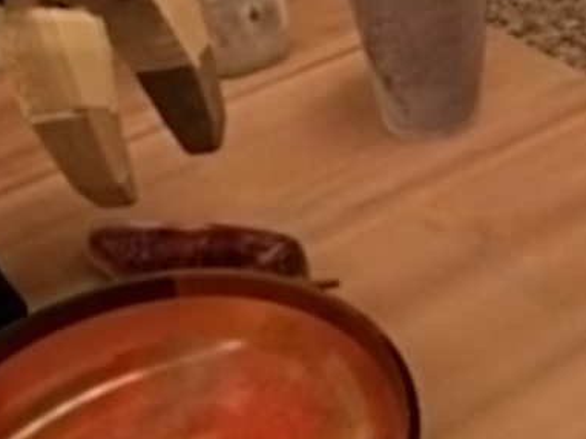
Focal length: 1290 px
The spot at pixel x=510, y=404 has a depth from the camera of 559 mm.
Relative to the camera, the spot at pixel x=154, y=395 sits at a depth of 582 mm.
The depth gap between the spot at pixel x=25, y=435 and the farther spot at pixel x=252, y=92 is 248 mm.
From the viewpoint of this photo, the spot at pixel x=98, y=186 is 588 mm away.
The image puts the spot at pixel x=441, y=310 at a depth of 616 mm.
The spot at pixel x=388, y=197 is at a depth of 700 mm.
